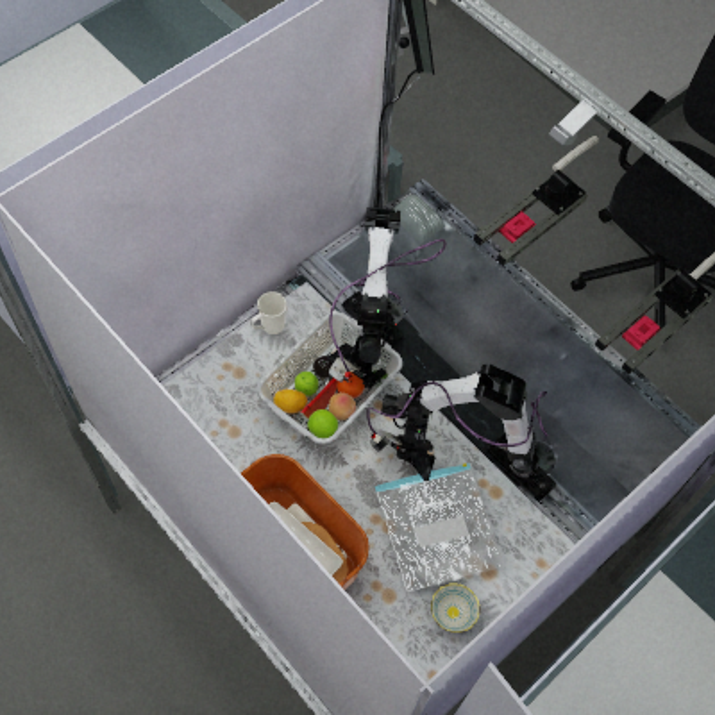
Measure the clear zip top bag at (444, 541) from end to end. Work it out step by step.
True size ≈ 27.6 cm
Endpoints: (426, 480), (456, 580)
Apparent size = √((456 − 426)² + (580 − 480)²) = 104 px
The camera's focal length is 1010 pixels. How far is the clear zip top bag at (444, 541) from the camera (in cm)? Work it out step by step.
Distance from the camera = focal length × true size / apparent size = 1010 × 27.6 / 104 = 268.0 cm
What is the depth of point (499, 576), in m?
2.599
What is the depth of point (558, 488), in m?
2.728
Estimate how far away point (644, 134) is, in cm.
200.7
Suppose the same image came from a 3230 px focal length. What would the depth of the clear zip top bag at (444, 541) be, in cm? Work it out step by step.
Distance from the camera = focal length × true size / apparent size = 3230 × 27.6 / 104 = 857.2 cm
